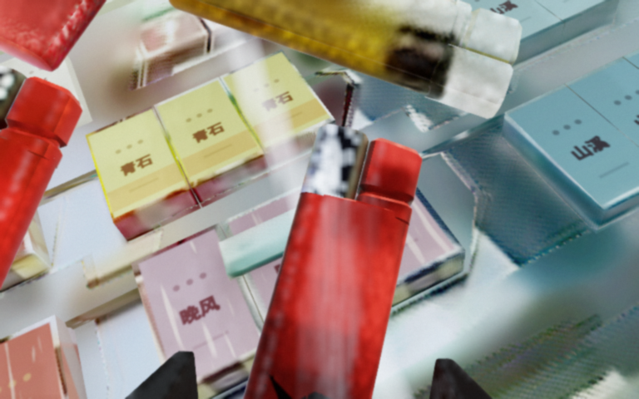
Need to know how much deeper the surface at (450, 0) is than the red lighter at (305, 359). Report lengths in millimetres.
~26 mm
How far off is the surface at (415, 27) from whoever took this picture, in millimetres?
~127 mm
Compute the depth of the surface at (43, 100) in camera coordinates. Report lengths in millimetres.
~121 mm
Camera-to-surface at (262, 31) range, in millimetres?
~131 mm
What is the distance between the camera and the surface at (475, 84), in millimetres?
~123 mm
